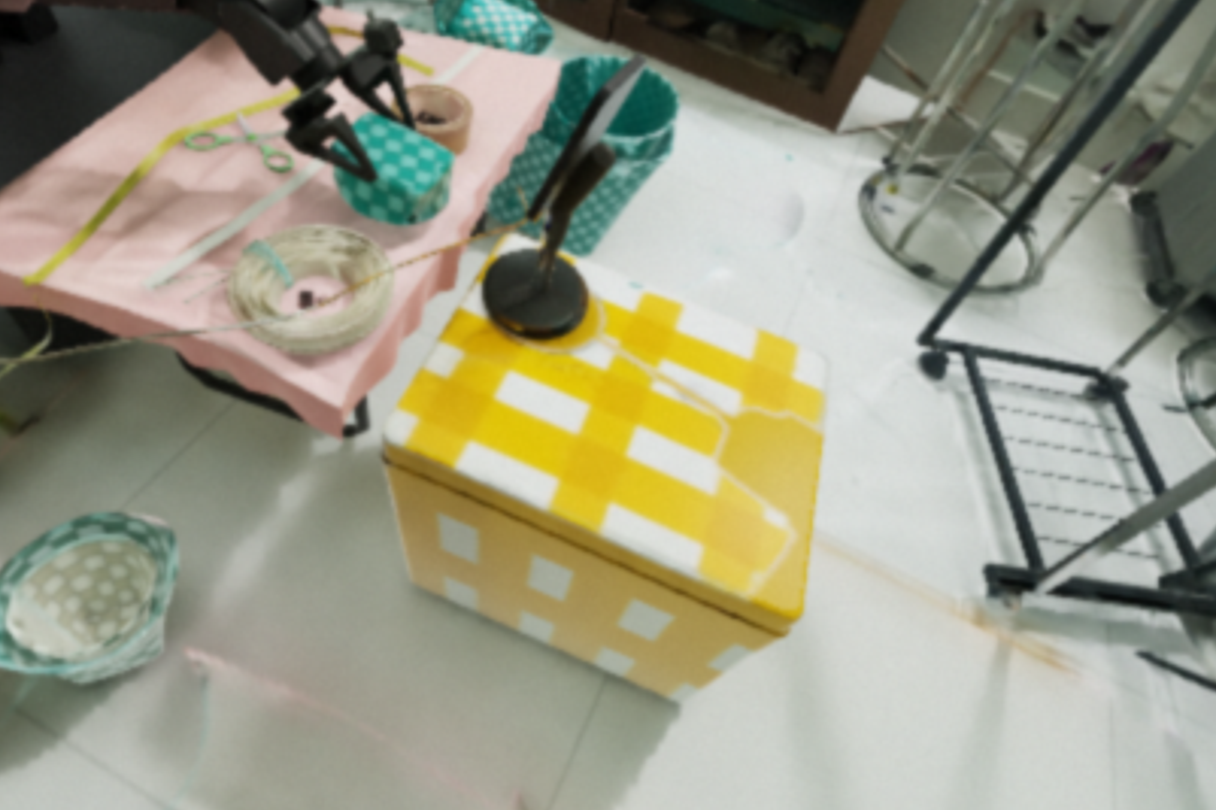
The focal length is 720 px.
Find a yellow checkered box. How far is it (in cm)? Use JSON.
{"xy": [577, 462], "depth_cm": 61.0}
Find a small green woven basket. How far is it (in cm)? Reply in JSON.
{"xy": [401, 168], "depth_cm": 74.8}
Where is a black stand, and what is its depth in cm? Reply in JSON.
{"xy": [523, 298], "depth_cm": 69.9}
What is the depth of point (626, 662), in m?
0.780
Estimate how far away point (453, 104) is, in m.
0.925
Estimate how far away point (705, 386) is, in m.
0.692
